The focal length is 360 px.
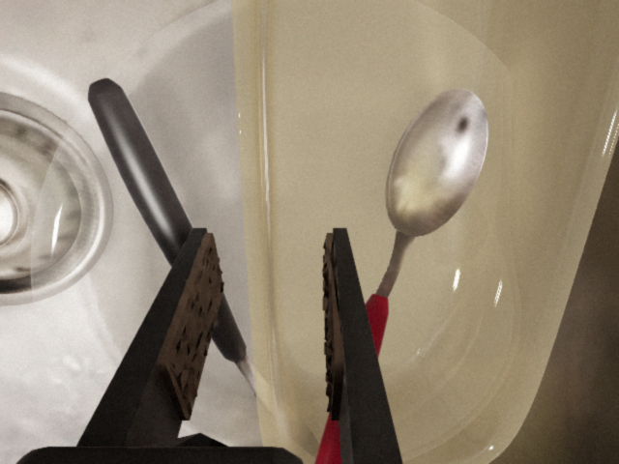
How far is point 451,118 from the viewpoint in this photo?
14.1 centimetres

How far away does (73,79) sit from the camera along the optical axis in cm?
14.0

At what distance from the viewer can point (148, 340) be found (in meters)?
0.078

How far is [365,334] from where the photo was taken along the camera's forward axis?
7.9cm

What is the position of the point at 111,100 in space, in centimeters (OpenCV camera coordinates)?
(-6.1, -4.1, 11.3)

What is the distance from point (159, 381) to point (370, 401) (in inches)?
1.71

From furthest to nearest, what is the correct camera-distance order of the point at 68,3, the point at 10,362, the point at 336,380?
the point at 10,362 > the point at 68,3 > the point at 336,380

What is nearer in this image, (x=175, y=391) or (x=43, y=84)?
(x=175, y=391)

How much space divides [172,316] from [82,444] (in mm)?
28

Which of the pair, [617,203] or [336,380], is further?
[617,203]

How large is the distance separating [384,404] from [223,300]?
8.6cm

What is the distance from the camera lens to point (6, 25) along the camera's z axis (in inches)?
5.14

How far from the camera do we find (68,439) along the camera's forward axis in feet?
0.562

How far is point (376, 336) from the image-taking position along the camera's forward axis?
0.143 metres

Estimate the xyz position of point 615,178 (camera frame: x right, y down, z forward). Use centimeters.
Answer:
(10.2, -1.8, 12.1)

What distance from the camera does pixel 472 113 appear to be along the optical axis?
0.456 ft

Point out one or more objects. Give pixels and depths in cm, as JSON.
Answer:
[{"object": "red handled spoon", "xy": [433, 159], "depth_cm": 14.8}, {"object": "black handled knife", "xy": [162, 217], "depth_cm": 12.5}, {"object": "sink drain strainer", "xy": [23, 107], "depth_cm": 13.7}]
